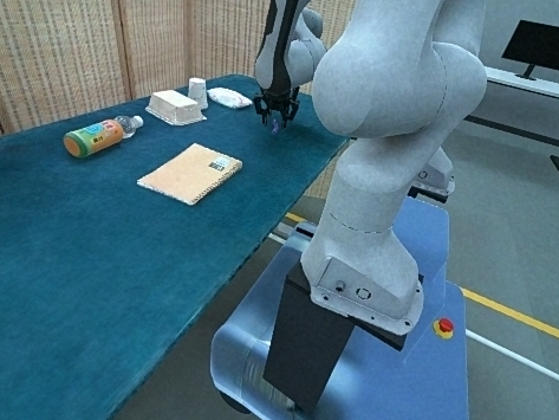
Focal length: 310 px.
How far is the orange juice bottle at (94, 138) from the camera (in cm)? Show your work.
Real span ≈ 18.1 cm
Endpoints: (66, 148), (138, 124)
Span in the image = sqrt((138 - 66)^2 + (148 - 124)^2) = 76 px
Depth = focal length * real span / span in the image = 310 * 18.1 / 76 = 73.8 cm
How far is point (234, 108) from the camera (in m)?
1.16
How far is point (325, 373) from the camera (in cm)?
61.3
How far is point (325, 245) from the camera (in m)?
0.49
